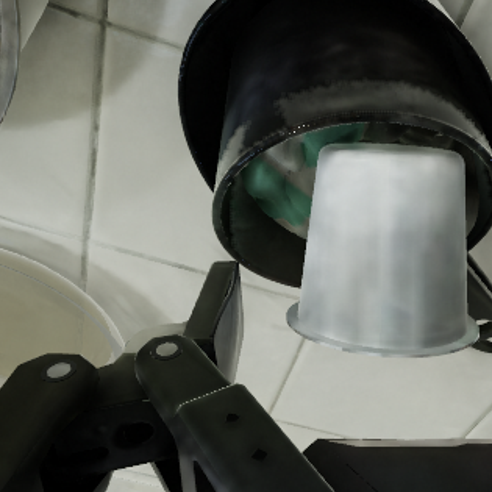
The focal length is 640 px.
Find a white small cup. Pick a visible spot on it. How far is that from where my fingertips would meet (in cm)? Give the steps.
Where the fingertips would meet: at (382, 278), depth ≈ 17.6 cm
White small cup: at (394, 266), depth ≈ 14.5 cm
Forward = object depth − fingertip depth = 14.5 − 17.6 = -3.1 cm
Right of the fingertips ≈ 0.1 cm
Down from the fingertips ≈ -0.6 cm
Total distance = √(forward² + right² + down²) = √((-3.1)² + 0.1² + (-0.6)²) = 3.2 cm
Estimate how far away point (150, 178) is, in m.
0.263
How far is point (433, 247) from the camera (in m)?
0.147
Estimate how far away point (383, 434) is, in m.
0.384
